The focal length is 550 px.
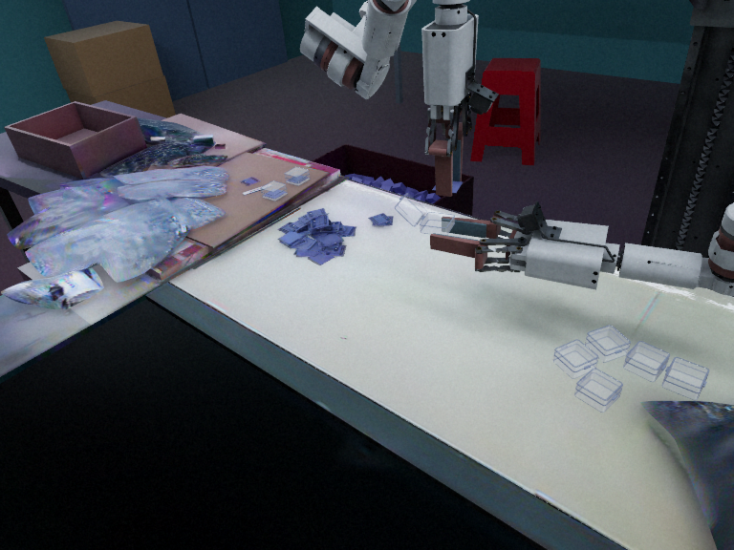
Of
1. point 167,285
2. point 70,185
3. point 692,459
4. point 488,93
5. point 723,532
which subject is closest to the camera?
point 723,532

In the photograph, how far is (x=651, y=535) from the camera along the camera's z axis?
0.492m

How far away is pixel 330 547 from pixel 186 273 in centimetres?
52.9

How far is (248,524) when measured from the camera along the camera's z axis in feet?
1.768

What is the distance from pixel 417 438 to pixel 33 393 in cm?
49.6

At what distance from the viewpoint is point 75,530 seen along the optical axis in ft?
1.798

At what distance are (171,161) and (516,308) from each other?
2.755ft

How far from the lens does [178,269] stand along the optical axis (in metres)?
0.903

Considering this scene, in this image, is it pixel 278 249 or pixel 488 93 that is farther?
pixel 278 249

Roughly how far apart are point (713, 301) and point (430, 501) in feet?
1.595

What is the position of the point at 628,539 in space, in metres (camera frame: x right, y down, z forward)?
(0.232, 0.235, 0.491)

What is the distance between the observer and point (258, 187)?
42.88 inches

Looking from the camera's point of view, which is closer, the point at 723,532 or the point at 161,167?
the point at 723,532

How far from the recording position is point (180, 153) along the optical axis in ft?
4.101

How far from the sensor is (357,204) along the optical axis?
1046mm

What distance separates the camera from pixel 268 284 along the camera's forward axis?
0.856 meters

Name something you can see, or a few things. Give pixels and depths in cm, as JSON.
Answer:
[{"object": "open box", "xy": [77, 147], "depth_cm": 117.4}, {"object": "clear box", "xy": [607, 341], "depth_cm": 66.6}, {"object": "brown cardboard sheet", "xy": [240, 217], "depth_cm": 99.9}]

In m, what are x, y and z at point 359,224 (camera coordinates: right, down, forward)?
(-0.013, -0.089, 0.983)
